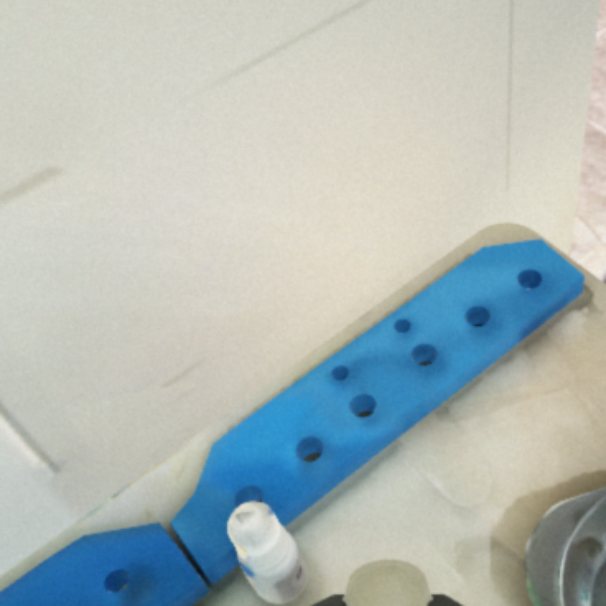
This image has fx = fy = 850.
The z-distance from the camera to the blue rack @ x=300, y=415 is 37 centimetres.
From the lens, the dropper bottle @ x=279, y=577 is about 32 centimetres away.
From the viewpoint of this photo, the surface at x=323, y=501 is 36 centimetres away.
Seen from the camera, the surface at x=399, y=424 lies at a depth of 36 centimetres.
